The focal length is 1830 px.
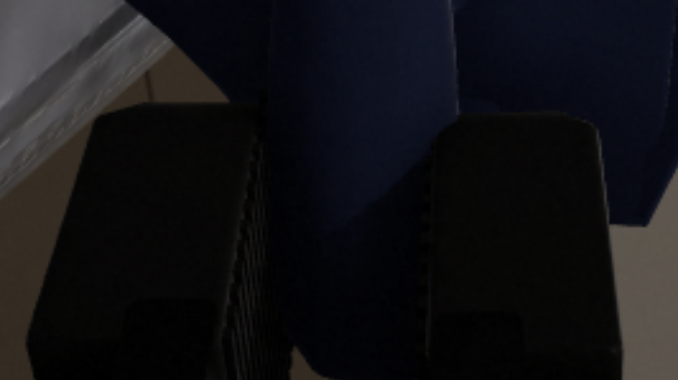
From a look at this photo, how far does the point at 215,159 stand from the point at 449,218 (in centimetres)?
1.2

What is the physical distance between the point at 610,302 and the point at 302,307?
0.018m

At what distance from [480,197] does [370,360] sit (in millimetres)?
12

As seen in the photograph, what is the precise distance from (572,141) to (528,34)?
0.043 feet

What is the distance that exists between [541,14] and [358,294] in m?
0.020

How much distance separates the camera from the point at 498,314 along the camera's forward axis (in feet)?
0.263

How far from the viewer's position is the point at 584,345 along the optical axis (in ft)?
0.257

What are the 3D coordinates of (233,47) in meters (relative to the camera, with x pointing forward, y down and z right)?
(0.108, -0.008, -0.006)

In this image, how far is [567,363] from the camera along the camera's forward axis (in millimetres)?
79

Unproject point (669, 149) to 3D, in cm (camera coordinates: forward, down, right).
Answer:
(10.4, -0.2, 1.9)

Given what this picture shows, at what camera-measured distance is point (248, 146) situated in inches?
3.52

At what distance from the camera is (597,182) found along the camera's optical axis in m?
0.086

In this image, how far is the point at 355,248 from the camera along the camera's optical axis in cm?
9.0

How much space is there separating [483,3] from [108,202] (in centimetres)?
2.5

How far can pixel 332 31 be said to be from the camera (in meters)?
0.089

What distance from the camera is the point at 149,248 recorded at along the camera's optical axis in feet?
0.276

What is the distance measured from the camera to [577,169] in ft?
0.285

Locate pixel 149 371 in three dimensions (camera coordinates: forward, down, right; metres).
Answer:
(0.078, 0.008, -0.008)
